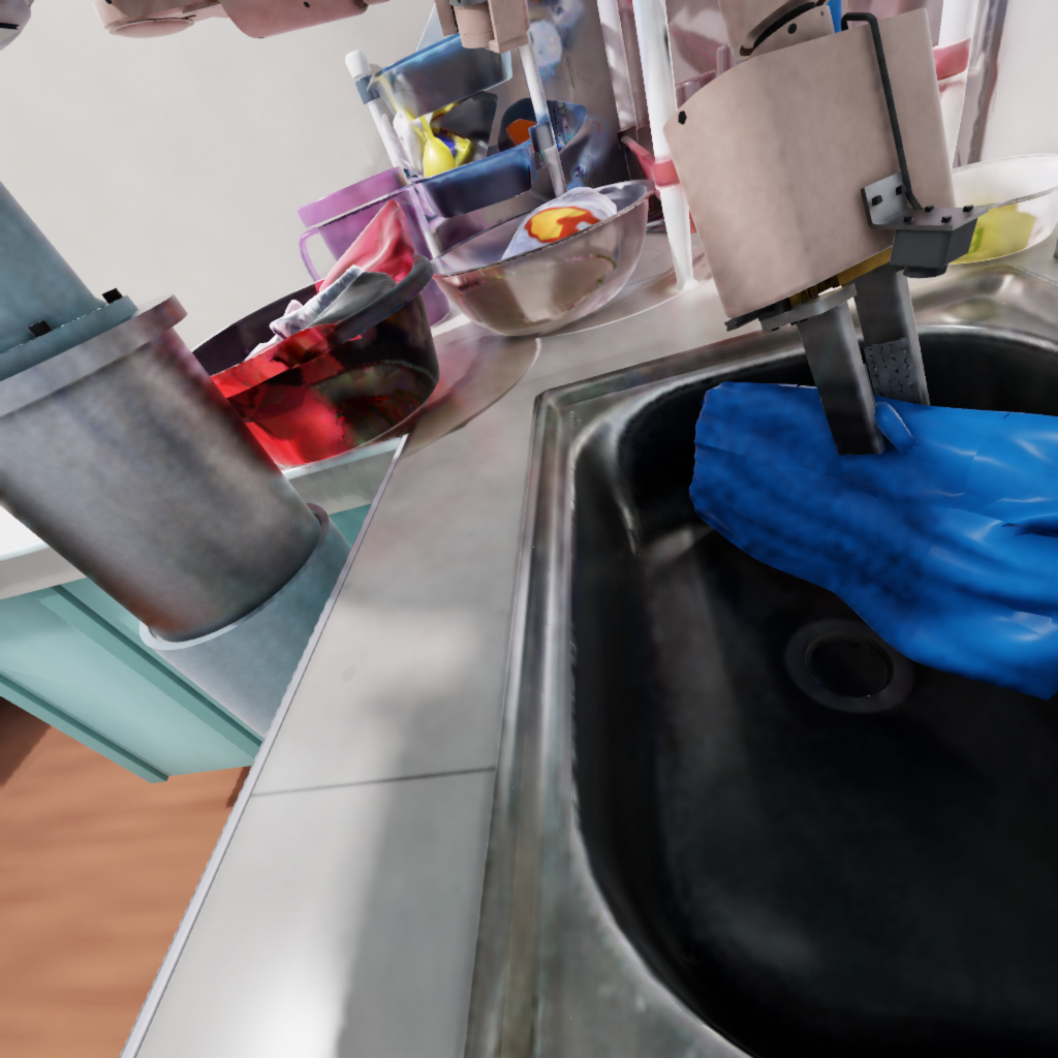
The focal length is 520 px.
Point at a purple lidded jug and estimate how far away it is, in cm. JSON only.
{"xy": [369, 193], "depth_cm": 67.8}
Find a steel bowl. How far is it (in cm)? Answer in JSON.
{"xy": [466, 277], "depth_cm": 56.9}
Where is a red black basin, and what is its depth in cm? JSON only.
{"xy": [299, 427], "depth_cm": 51.2}
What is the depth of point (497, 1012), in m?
0.17
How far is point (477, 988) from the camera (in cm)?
17.2
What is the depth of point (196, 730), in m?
1.00
